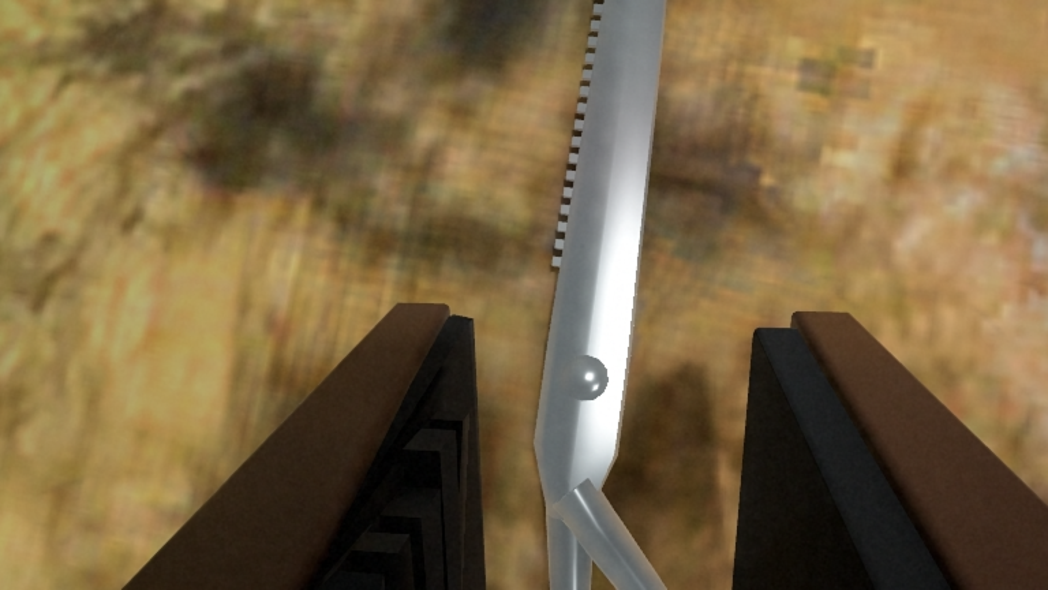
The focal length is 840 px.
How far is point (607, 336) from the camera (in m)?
0.090
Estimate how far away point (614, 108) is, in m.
0.094
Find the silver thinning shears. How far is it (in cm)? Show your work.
Position in the image: (580, 398)
Endpoints: (600, 4), (600, 570)
Apparent span = 570 - 4 = 566 px
Physical span: about 6.3 cm
Distance = focal length * physical span / apparent span = 840 * 6.3 / 566 = 9.3 cm
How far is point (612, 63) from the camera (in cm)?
9.4
